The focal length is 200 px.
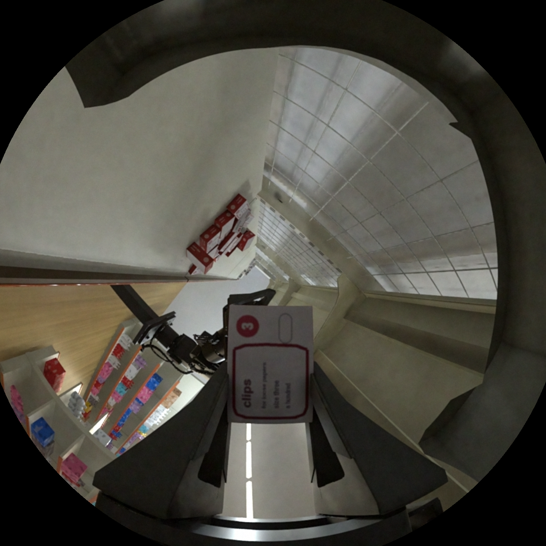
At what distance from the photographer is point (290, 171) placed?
1.398 feet

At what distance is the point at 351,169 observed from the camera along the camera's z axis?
0.290 m

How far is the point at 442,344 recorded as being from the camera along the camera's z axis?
0.191 m

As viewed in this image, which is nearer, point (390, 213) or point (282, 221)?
point (390, 213)

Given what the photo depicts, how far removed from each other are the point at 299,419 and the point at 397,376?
26.4 cm

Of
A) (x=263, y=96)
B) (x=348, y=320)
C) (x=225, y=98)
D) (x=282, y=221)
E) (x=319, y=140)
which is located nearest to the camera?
(x=225, y=98)

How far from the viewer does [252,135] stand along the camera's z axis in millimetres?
235

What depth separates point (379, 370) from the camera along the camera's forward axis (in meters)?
0.284

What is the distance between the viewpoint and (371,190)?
296mm

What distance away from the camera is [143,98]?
3.05 inches

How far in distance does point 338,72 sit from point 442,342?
0.364 metres

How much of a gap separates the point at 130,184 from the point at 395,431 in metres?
0.377

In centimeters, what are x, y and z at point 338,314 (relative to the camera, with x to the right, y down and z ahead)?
(16.9, 10.7, 50.0)

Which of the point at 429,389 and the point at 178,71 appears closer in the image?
the point at 178,71

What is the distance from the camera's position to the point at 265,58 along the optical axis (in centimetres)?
11.6

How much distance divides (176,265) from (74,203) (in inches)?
11.53

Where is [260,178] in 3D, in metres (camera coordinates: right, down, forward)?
(-0.027, -0.207, 0.413)
